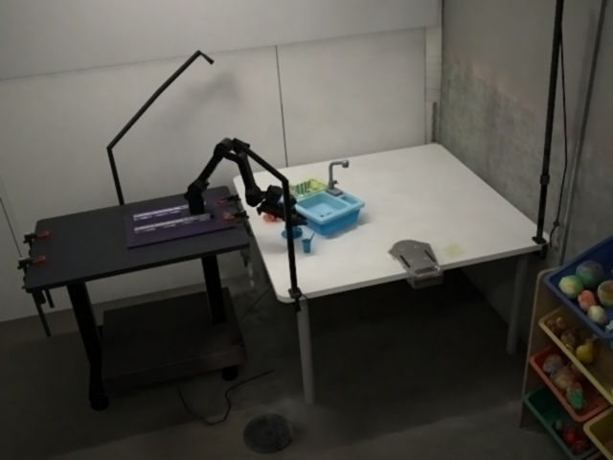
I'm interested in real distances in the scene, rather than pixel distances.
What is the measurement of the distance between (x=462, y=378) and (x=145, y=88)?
2.076 m

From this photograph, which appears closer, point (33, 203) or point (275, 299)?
point (33, 203)

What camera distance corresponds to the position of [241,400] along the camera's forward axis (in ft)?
9.478

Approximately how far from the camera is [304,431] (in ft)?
8.864

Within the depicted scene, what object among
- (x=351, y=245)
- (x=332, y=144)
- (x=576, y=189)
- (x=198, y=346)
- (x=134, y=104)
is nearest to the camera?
(x=576, y=189)

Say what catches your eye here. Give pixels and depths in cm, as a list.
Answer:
- yellow green dish basket (317, 183): 308.0 cm
- grey toy tap (345, 163): 282.2 cm
- blue toy sink (315, 212): 295.6 cm
- grey metal mounting plate (421, 264): 255.3 cm

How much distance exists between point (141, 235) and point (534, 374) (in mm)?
1723

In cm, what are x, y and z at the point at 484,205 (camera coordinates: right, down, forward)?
(84.7, -11.6, 299.2)

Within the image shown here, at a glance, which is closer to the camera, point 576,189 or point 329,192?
point 576,189

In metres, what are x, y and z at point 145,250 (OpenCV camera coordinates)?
(-0.670, 0.085, 2.606)

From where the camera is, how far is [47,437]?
2.767 m

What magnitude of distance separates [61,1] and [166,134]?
78.2cm

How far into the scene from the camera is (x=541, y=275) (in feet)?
7.412

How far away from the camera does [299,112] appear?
339.1 cm

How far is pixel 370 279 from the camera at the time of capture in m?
2.517

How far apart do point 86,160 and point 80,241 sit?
2.219 feet

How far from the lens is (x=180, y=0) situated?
2.966 meters

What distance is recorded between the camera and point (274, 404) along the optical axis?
2850 mm
